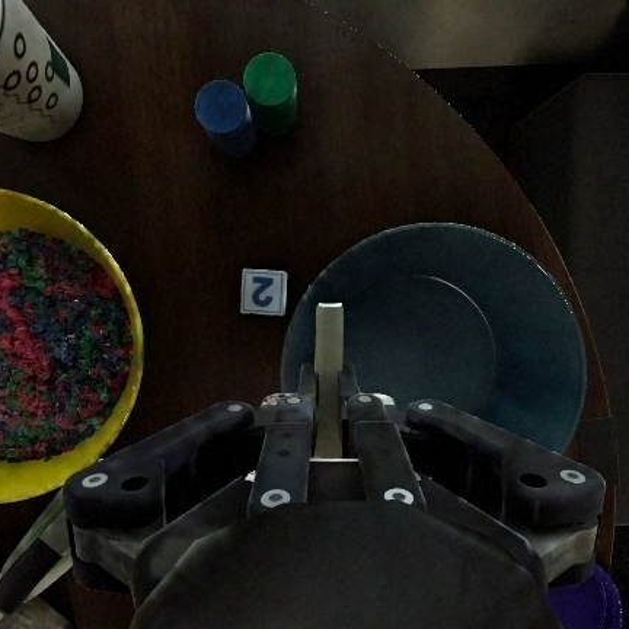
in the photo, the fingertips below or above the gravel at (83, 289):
below
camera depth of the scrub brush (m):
0.291
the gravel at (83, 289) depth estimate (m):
0.311
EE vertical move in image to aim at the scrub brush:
down
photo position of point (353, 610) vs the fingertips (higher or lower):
lower
